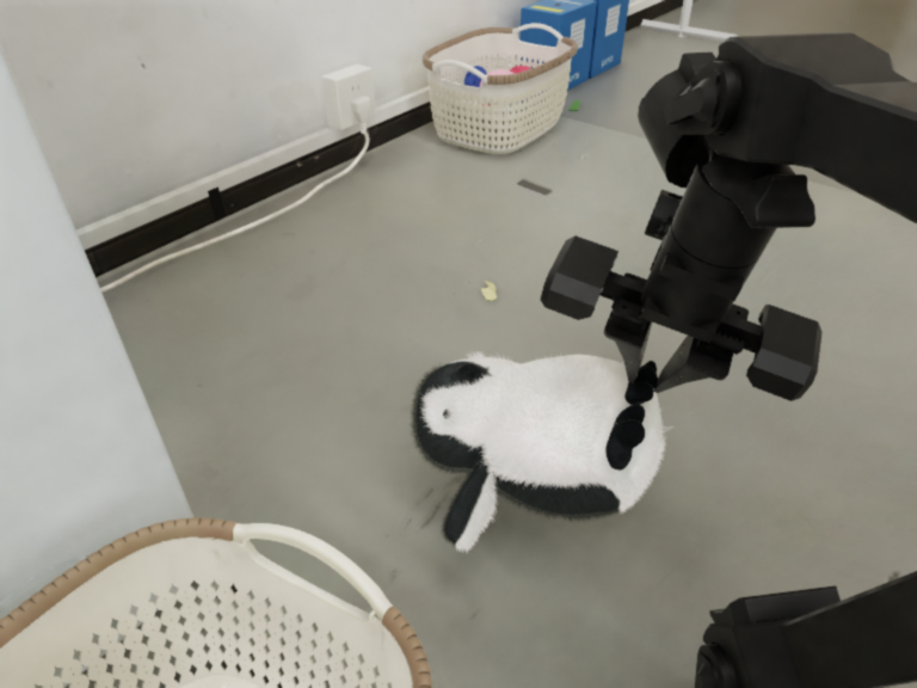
Seen from the camera, of the white basket @ (93, 600) and the basket @ (467, 44) the further one is the basket.
The real width of the basket @ (467, 44) is about 0.27 m.
